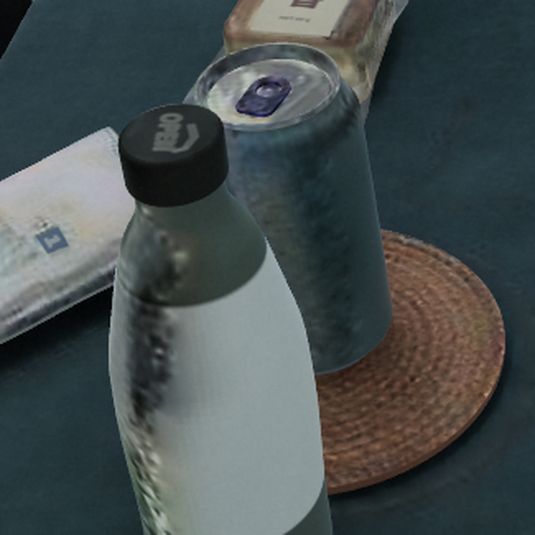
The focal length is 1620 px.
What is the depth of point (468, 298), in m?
0.675
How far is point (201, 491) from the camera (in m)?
0.512
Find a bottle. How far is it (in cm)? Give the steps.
Position in the image: (260, 455)
Endpoints: (118, 429), (316, 393)
Apparent span = sqrt((316 - 118)^2 + (429 - 393)^2) = 201 px
Real span ≈ 6.4 cm
Distance from the camera = focal length * real span / apparent span = 1620 * 6.4 / 201 = 51.6 cm
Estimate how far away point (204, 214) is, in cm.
46.5
